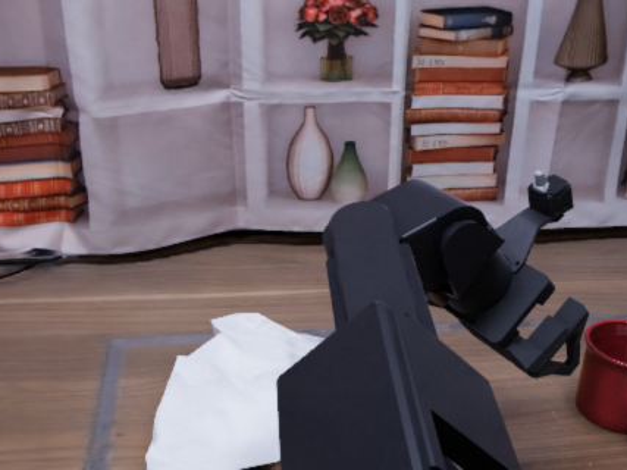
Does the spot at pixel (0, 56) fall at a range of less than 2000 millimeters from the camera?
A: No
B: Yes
B
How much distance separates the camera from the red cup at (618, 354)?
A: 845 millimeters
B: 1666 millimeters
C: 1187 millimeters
A
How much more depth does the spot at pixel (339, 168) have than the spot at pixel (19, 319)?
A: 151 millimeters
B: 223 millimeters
A
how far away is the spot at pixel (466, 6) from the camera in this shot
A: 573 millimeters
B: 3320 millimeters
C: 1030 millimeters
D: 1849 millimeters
C
